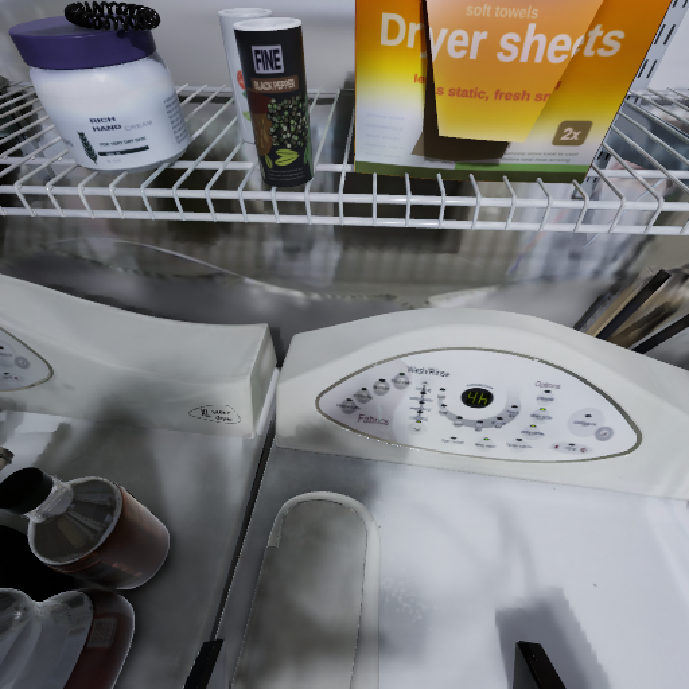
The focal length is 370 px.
[INFO] depth of the white jar at (113, 106) (cm): 26.6
[INFO] camera range to the small black container at (269, 90) (cm): 23.0
[INFO] est. distance the white jar at (113, 106) to the small black container at (269, 90) (cm): 12.5
